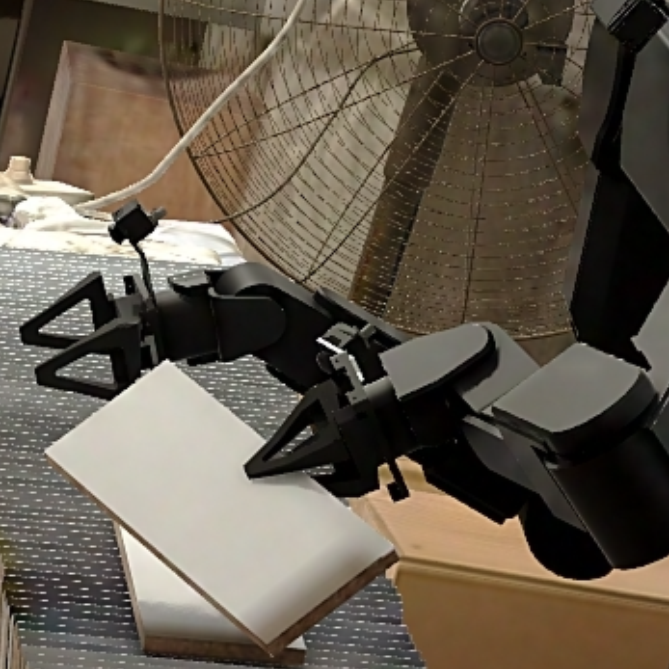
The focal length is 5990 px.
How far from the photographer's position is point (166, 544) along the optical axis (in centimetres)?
426.8

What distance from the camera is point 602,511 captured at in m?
3.976

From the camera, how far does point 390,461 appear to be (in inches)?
168.55

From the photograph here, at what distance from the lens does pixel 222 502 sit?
14.044 feet

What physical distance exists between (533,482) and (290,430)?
0.246 meters

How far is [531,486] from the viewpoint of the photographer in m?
4.165

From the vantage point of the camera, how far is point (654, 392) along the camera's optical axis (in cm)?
398.5

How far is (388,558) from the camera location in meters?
4.195

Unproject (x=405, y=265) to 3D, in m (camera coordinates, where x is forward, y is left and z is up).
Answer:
(5.924, -0.071, 0.069)

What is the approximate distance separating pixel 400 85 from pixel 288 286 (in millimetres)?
1162

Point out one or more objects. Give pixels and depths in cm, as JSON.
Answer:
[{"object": "white board", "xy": [143, 471], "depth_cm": 433.0}]

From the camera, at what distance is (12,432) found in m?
4.756

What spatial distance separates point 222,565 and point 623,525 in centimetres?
37.8

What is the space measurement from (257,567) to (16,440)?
560 mm

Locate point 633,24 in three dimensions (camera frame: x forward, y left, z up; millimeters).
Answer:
(4408, -220, 228)
